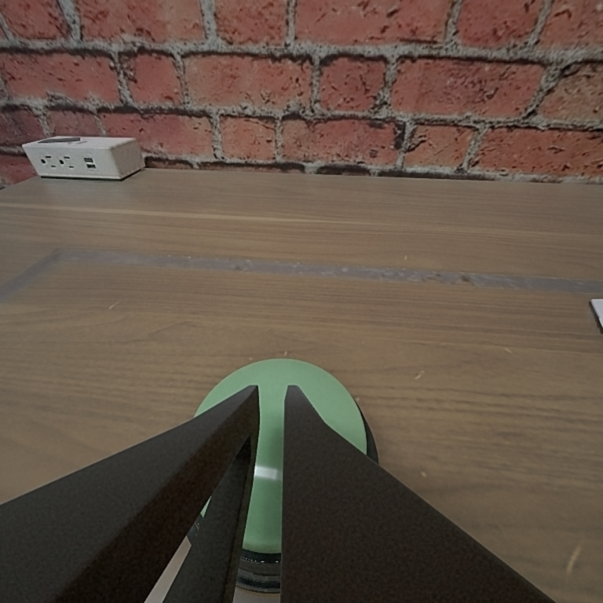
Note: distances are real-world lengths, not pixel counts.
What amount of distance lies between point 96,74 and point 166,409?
1.732 ft

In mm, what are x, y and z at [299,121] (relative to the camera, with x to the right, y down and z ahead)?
(-3, -266, 415)

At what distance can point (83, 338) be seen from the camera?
19.2 centimetres

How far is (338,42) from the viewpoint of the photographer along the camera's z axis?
353 millimetres

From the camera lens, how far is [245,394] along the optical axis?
7.0 cm

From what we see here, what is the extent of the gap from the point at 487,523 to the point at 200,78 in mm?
544

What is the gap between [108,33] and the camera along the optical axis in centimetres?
38.4

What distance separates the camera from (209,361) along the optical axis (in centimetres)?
17.7

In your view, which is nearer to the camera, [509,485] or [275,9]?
[509,485]

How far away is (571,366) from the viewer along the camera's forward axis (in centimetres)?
17.5

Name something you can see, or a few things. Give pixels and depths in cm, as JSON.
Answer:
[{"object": "white box", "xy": [42, 154], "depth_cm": 41.4}]

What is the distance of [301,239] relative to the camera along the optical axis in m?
0.295

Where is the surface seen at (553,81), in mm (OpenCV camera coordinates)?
(316, -275, 351)

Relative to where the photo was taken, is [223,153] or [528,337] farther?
[223,153]

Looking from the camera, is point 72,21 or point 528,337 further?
point 72,21

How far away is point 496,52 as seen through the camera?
0.342 m

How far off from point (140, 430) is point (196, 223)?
0.240 metres

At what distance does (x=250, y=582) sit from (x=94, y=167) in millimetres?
523
